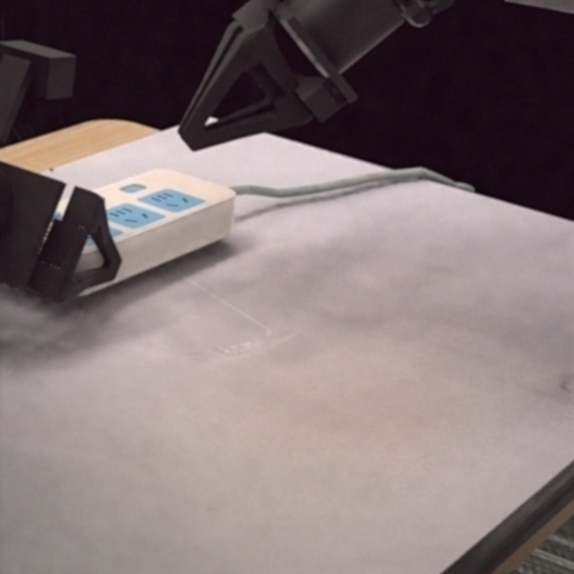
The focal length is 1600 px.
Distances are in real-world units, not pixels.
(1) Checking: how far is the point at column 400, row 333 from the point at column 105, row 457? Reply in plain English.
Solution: Straight-line distance, the point at column 400, row 333 to the point at column 105, row 457: 9.5 in.
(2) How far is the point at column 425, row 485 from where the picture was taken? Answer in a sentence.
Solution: The estimated depth of the point at column 425, row 485 from the camera is 32.1 in.
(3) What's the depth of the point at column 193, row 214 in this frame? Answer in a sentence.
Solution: The distance between the lens and the point at column 193, row 214 is 41.0 in.
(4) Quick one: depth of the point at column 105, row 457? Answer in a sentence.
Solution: The distance from the camera to the point at column 105, row 457 is 32.1 in.
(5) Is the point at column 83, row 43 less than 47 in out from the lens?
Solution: No
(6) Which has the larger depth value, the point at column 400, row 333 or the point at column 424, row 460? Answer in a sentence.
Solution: In terms of distance to the camera, between the point at column 400, row 333 and the point at column 424, row 460 the larger belongs to the point at column 400, row 333.
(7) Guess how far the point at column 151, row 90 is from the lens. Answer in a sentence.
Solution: The point at column 151, row 90 is at a depth of 92.9 in.
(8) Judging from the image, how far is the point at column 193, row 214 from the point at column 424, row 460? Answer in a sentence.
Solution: From the point at column 193, row 214 to the point at column 424, row 460 it is 10.9 in.
